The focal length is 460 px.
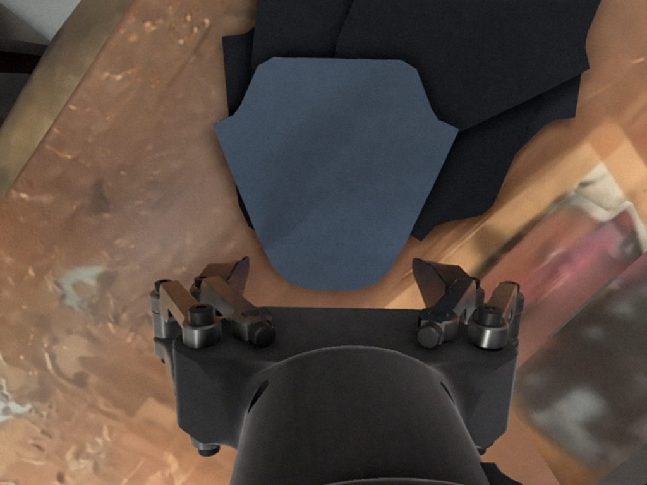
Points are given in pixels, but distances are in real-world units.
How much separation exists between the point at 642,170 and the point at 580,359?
116mm

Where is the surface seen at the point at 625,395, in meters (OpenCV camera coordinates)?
(0.111, 0.056, 0.169)

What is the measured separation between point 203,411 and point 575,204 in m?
0.216

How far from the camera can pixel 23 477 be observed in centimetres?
29.6

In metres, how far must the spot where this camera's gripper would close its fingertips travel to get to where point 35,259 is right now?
0.160

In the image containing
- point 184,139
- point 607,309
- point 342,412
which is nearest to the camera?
point 342,412

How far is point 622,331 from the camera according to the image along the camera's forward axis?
18.7cm

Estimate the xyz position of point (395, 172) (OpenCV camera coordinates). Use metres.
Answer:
(0.035, -0.034, 0.223)

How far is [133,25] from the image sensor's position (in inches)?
8.42

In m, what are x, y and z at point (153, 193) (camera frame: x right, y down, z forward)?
(-0.088, -0.025, 0.239)

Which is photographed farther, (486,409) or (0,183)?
(0,183)

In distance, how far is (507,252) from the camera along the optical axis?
0.252 meters

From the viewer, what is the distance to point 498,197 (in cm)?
24.5

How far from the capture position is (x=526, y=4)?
0.201 meters

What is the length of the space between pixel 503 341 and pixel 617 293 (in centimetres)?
11.3

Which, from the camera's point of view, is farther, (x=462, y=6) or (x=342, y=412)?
(x=462, y=6)

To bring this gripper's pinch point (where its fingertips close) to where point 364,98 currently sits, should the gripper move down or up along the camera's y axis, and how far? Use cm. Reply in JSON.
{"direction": "up", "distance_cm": 7.4}

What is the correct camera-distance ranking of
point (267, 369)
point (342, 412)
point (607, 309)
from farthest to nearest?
point (607, 309), point (267, 369), point (342, 412)

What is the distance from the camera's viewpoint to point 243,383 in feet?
0.352

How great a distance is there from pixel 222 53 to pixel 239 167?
2.11 inches

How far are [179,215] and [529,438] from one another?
258mm

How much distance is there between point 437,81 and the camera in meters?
0.209

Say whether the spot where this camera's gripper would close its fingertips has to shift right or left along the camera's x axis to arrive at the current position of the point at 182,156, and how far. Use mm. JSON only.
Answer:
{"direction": "left", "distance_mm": 75}

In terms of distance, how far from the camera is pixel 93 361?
270 millimetres

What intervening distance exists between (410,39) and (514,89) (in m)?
0.054

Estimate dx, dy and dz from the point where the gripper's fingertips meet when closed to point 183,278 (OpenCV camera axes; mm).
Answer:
(-81, 11, 16)

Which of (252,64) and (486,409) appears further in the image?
(252,64)
